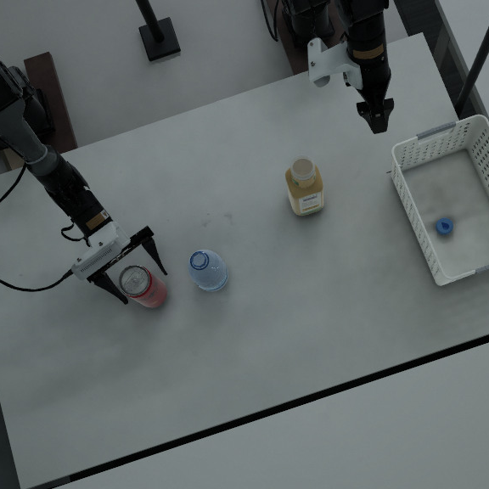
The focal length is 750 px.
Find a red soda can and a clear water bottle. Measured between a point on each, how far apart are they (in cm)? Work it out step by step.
Red soda can: pixel (148, 289), depth ~ 128.7 cm
Clear water bottle: pixel (203, 266), depth ~ 127.8 cm
Offset in the image plane ~ 10.4 cm
Depth offset = 128.7 - 127.8 = 0.9 cm
Distance = sqrt(offset in the image plane**2 + depth offset**2) = sqrt(10.4**2 + 0.9**2) = 10.4 cm
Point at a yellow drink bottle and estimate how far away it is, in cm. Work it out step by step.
Position in the image: (309, 196)
Edge pixels: (287, 193), (323, 186)
Size in the image = sqrt((323 - 287)**2 + (193 - 186)**2) = 37 px
Physical size ~ 6.5 cm
Distance from the camera = focal length * physical size / size in the image = 750 * 6.5 / 37 = 131.8 cm
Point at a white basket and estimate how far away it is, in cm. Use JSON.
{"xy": [469, 202], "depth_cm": 141.6}
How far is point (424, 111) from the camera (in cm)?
146.4
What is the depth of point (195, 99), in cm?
155.0
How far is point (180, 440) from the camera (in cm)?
208.5
